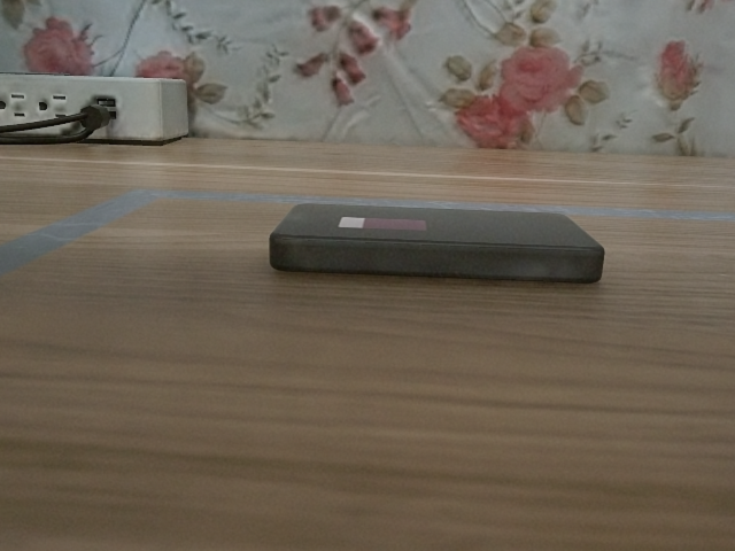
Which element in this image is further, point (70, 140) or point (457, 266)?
point (70, 140)

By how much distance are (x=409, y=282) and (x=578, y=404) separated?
0.081 meters

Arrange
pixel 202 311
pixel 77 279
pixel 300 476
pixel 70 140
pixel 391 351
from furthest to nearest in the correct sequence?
pixel 70 140, pixel 77 279, pixel 202 311, pixel 391 351, pixel 300 476

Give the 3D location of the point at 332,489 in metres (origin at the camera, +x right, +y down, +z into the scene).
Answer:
(-0.005, 0.031, 0.102)

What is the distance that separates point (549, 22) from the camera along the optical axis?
1.833ft

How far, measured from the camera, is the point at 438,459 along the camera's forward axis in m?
0.111

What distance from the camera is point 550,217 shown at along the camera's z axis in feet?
0.801

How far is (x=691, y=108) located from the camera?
57.0 centimetres

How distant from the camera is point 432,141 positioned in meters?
0.589

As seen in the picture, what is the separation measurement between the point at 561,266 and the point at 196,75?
452 millimetres

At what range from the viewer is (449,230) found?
0.219 metres

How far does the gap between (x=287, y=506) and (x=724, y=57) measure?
1.917 ft

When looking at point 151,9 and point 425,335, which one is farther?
point 151,9

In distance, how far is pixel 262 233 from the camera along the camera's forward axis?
0.851 feet

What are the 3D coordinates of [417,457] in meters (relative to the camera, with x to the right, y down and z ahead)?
(0.008, 0.028, 0.112)

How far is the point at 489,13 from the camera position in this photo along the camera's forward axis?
557 mm
